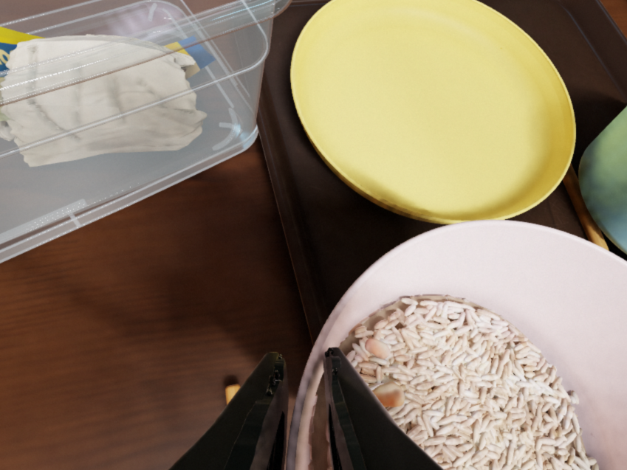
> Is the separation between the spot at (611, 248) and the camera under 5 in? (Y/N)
N.
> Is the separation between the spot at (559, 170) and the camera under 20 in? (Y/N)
Y.
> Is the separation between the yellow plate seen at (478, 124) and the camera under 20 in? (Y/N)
Y.
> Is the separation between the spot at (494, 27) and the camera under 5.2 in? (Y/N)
N.
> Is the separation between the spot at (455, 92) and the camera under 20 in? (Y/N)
Y.
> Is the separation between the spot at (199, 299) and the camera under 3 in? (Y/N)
N.
